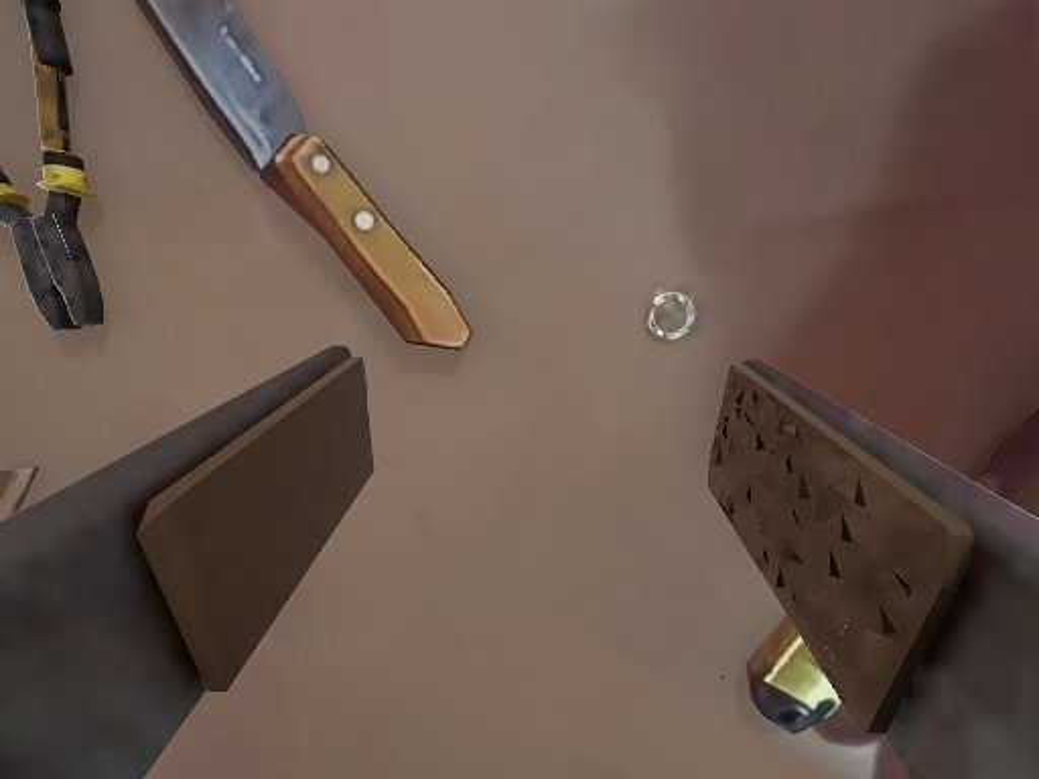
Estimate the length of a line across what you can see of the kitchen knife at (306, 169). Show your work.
Physical size ≈ 3.1 cm
Endpoints: (276, 192), (332, 150)
Size in pixels = √((332 - 276)² + (192 - 150)²) = 70 px
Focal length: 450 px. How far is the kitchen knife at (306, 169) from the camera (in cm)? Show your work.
Distance from the camera = focal length · physical size / size in pixels = 450 · 3.1 / 70 = 19.9 cm
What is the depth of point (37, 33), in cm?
19.6
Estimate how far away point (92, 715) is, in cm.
3.7
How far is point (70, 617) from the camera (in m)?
0.034
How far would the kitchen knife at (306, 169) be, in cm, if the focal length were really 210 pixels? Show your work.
Distance from the camera = focal length · physical size / size in pixels = 210 · 3.1 / 70 = 9.3 cm
